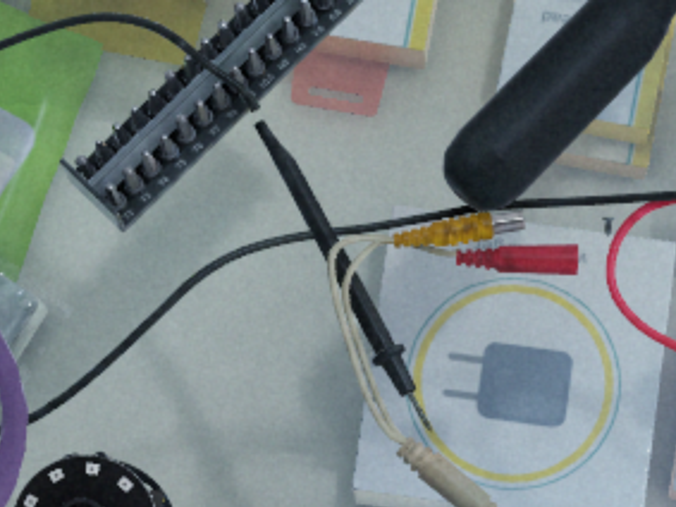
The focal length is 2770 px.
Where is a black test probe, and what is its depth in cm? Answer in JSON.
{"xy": [395, 352], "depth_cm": 95.8}
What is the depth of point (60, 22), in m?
0.973
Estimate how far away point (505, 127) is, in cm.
94.5
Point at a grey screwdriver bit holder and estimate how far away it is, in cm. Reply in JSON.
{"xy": [204, 120], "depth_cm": 97.2}
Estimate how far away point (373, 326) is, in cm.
96.1
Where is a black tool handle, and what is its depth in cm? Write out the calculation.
Location: (584, 51)
Edges: (531, 57), (593, 119)
Size in the image = √((593 - 531)² + (119 - 57)²) = 88 px
Physical size ≈ 3.0 cm
Distance from the camera = focal length × physical size / size in the image = 2770 × 3.0 / 88 = 94.4 cm
